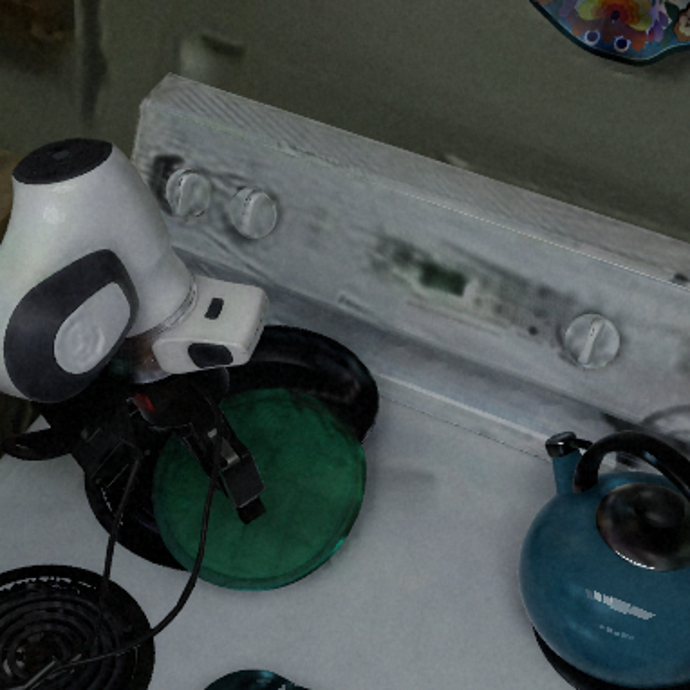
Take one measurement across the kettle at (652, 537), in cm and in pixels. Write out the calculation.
Real span ≈ 7.2 cm
Opposite edges: (652, 482), (652, 570)
Apparent span = 570 − 482 = 88 px
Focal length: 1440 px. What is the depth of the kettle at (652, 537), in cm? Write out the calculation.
Distance = focal length × real span / apparent span = 1440 × 7.2 / 88 = 117.8 cm
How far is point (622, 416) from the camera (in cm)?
126.4
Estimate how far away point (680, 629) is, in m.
1.137
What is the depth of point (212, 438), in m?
1.100
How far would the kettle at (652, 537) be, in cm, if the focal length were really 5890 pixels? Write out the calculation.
Distance = focal length × real span / apparent span = 5890 × 7.2 / 88 = 481.9 cm
